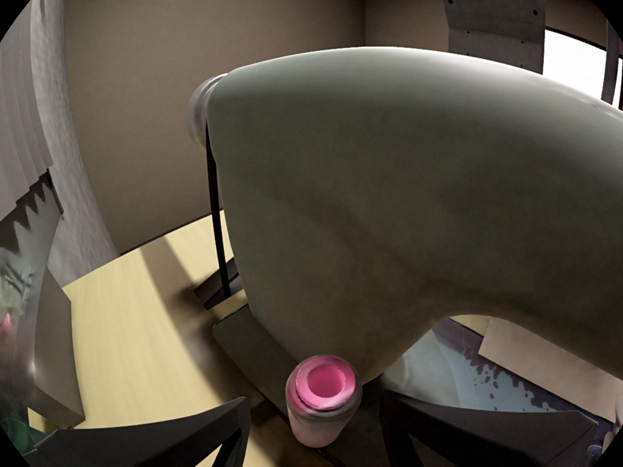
Distance of the rectangular box at pixel (48, 320) from the lens (centimetres)?
about 15.0 centimetres
If I drew a straight line from the rectangular box at pixel (48, 320) to the pink thread spool at pixel (320, 410), how long would it be (centimetres)?
about 29.2 centimetres
Tell me which of the spot at (163, 151) and the pink thread spool at pixel (320, 410) is more distant from the lens.
the spot at (163, 151)
